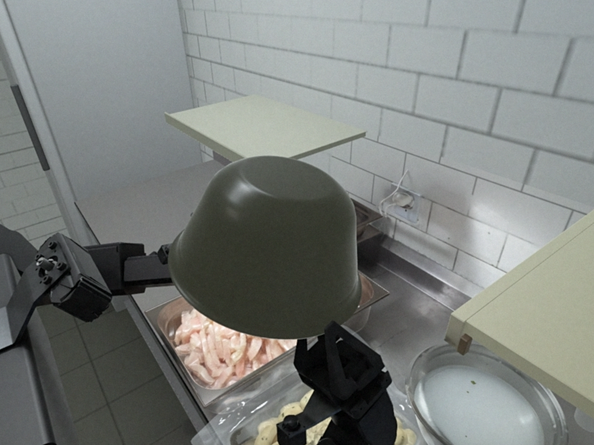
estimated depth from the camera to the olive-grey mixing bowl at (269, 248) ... 0.413 metres
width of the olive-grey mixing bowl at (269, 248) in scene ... 0.241 metres
